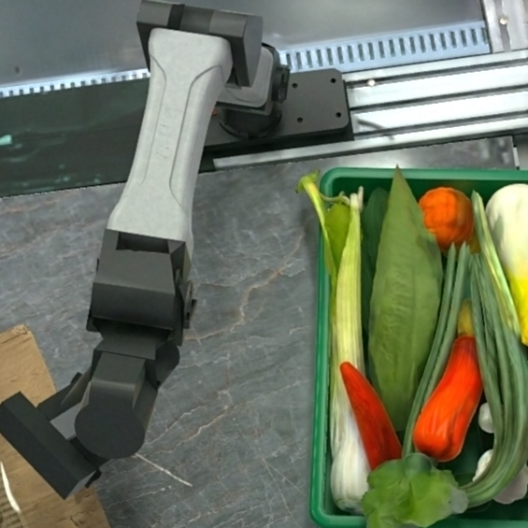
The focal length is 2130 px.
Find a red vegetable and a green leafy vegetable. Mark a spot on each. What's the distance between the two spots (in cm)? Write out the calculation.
Red vegetable: at (360, 399), depth: about 199.2 cm
Green leafy vegetable: at (412, 488), depth: about 192.8 cm
Gap in the image plane: about 8.9 cm
Depth gap = 199.2 - 192.8 = 6.4 cm
Distance = sqrt(gap in the image plane^2 + depth gap^2) = sqrt(8.9^2 + 6.4^2) = 11.0 cm
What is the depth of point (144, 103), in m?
2.23
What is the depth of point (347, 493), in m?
2.01
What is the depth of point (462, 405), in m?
1.98
